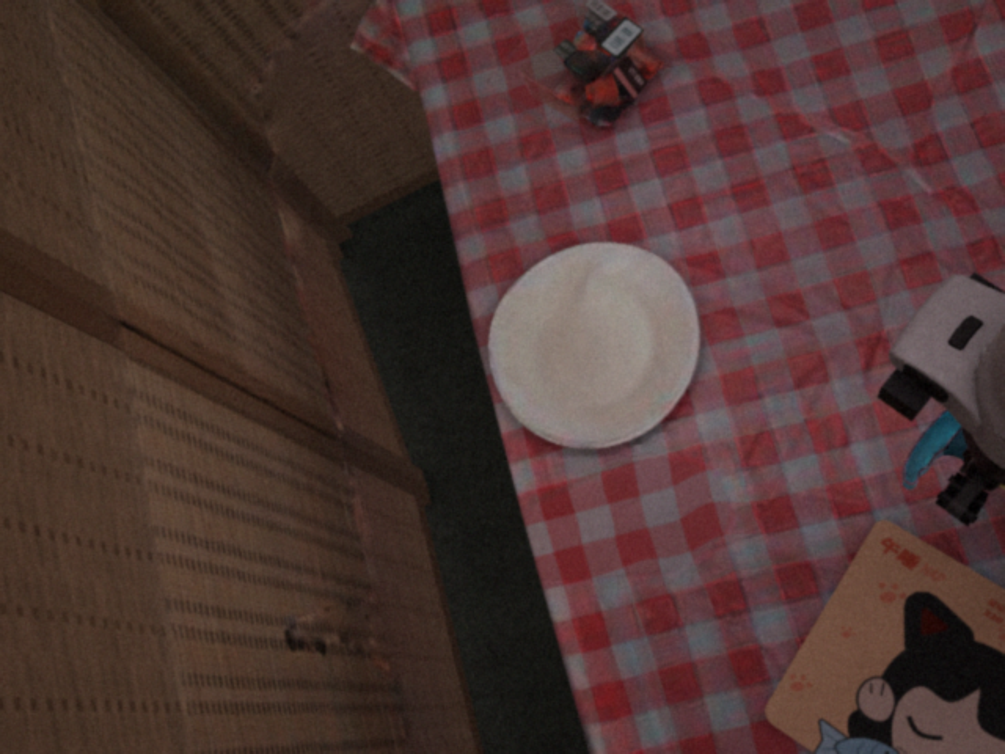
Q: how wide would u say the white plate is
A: ~20.5 cm
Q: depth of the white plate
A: ~113.4 cm
